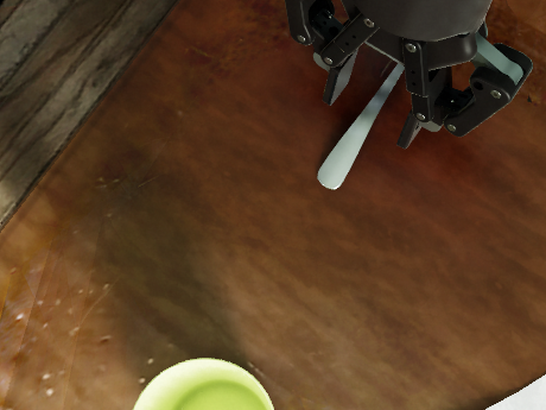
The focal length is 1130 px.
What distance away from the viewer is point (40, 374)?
2.209ft

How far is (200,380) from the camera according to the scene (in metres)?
0.65

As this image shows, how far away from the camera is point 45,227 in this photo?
2.260 ft

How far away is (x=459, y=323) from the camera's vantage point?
2.156ft

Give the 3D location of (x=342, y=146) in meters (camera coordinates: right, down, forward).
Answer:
(0.042, -0.035, 0.676)

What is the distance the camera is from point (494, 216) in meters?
0.67

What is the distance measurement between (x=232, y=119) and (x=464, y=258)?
16.4cm

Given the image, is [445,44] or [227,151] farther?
[227,151]

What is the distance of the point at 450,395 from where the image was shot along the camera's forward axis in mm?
651

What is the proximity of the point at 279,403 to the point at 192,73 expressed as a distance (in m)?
0.21

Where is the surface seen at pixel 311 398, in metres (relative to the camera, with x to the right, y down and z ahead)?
(0.023, 0.113, 0.657)

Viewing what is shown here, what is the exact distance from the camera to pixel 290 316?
667mm

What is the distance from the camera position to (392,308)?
0.66 meters

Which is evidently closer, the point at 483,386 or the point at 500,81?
the point at 500,81

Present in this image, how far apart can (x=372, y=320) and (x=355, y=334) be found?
0.042ft

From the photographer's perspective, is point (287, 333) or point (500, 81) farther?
point (287, 333)

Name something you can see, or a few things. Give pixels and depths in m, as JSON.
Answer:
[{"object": "silver spoon", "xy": [329, 180], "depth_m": 0.676}]

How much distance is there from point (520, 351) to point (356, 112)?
0.17 m
